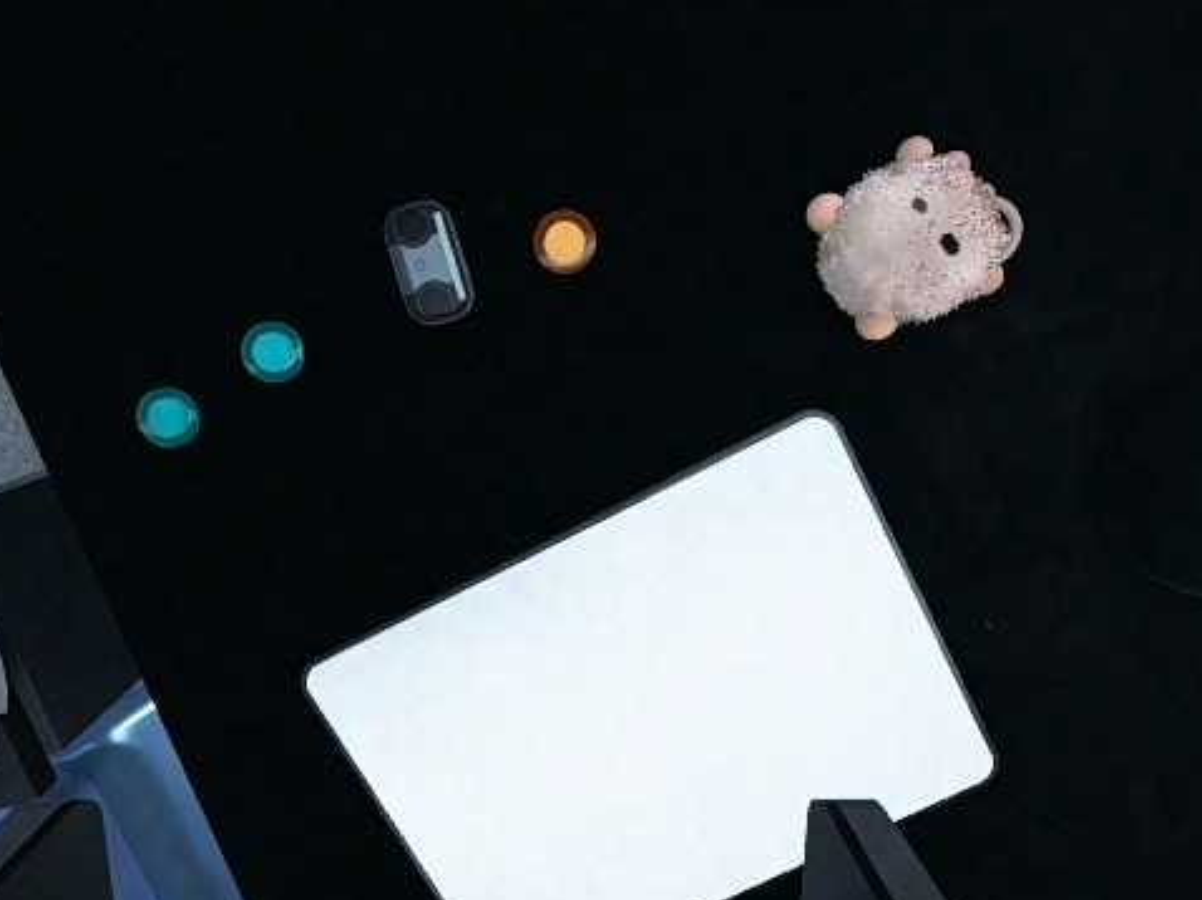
Query: How far should the jaws open to grab the orange token @ (562, 230), in inches?
Result: approx. 1.1in
Query: The plush toy @ (878, 237) — depth, in inches?
Result: approx. 10.6in
Query: Determine the distance from the plush toy @ (878, 237) to the white board @ (559, 682). [inches]
Result: approx. 10.1in
